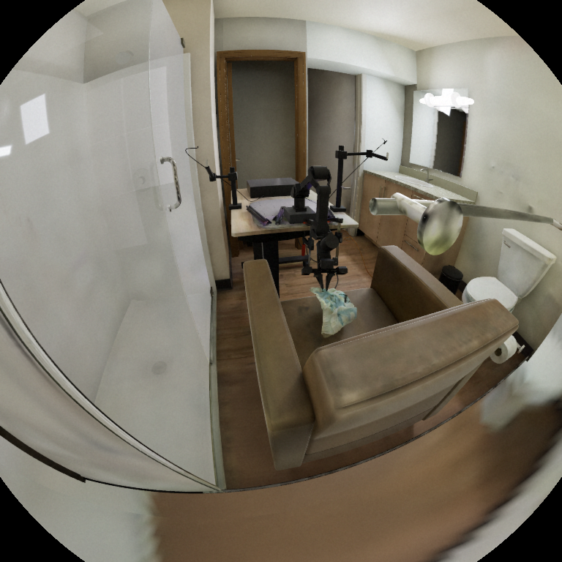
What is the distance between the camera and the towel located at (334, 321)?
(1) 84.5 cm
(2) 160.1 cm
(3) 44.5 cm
1
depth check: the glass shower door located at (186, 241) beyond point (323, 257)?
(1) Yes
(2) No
1
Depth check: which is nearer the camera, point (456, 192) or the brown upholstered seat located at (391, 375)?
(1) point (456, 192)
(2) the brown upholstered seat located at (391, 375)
2
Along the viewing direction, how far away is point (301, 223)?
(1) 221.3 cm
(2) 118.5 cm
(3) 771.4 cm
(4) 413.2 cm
2
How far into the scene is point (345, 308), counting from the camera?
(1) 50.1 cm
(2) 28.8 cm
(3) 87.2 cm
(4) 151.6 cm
3
